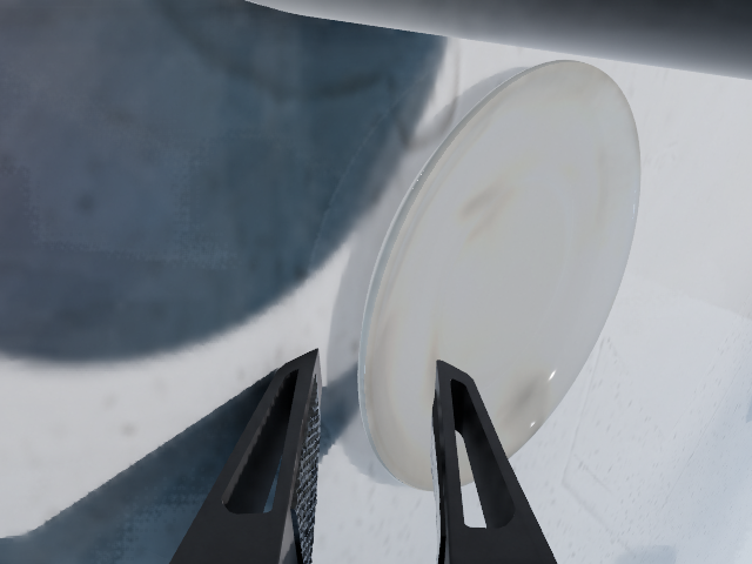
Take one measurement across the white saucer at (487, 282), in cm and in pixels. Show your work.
True size: about 11.2 cm
Opposite edges: (401, 482), (593, 65)
Size in the image = sqrt((593 - 401)^2 + (482 - 65)^2) = 459 px
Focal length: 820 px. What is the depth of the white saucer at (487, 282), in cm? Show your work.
Depth = focal length * true size / size in the image = 820 * 11.2 / 459 = 20.0 cm
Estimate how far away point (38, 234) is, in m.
0.121
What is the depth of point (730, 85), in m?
0.296
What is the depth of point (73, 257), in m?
0.126
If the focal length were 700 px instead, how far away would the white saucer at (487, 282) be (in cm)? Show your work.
Depth = focal length * true size / size in the image = 700 * 11.2 / 459 = 17.1 cm
